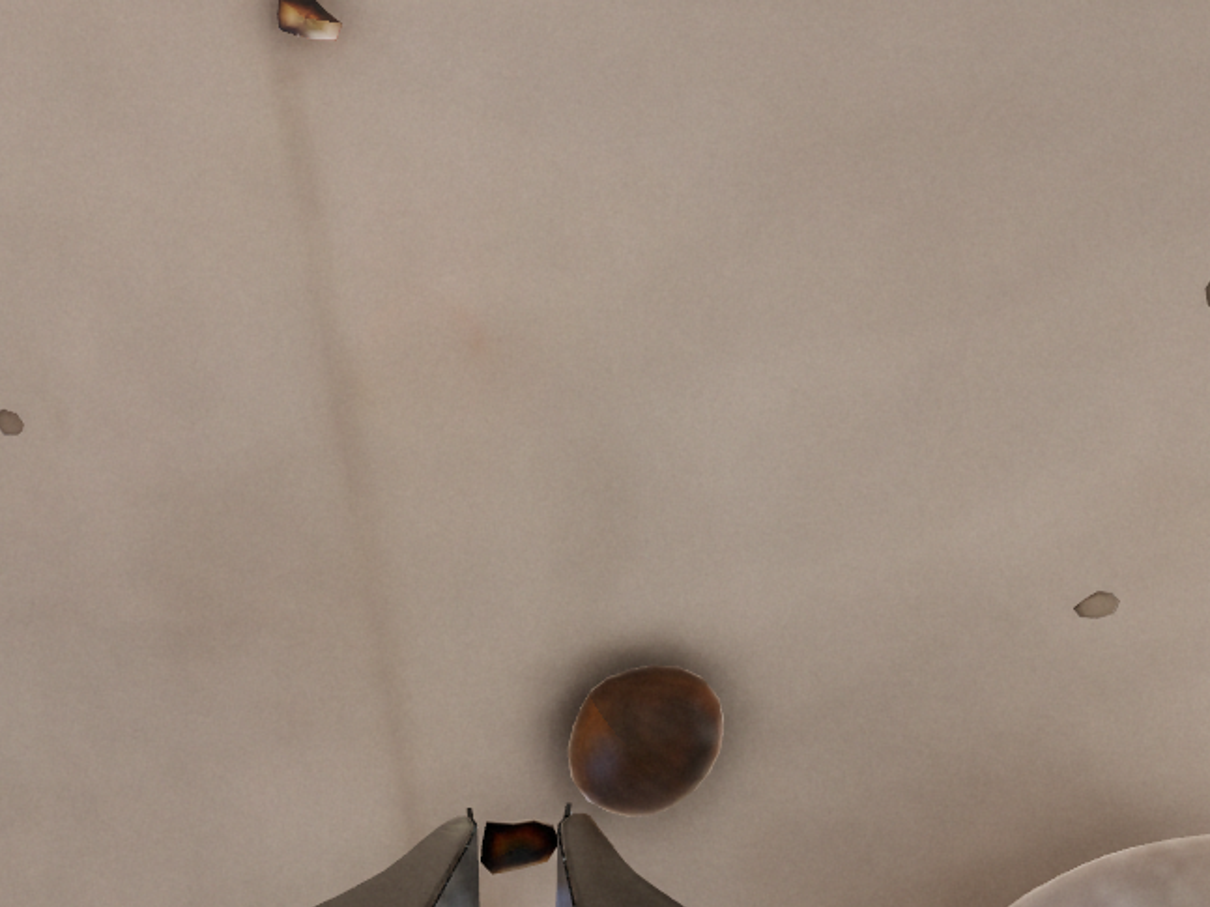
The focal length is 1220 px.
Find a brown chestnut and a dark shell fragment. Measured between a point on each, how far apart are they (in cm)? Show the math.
Brown chestnut: pixel (659, 722), depth ≈ 20.7 cm
Dark shell fragment: pixel (505, 853), depth ≈ 18.4 cm
Offset across the image ≈ 3.0 cm
Depth offset = 20.7 - 18.4 = 2.3 cm
Total distance = √(offset across the image² + depth offset²) = √(3.0² + 2.3²) = 3.8 cm
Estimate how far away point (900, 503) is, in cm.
21.8
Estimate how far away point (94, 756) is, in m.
0.218
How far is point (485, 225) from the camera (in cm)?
19.7
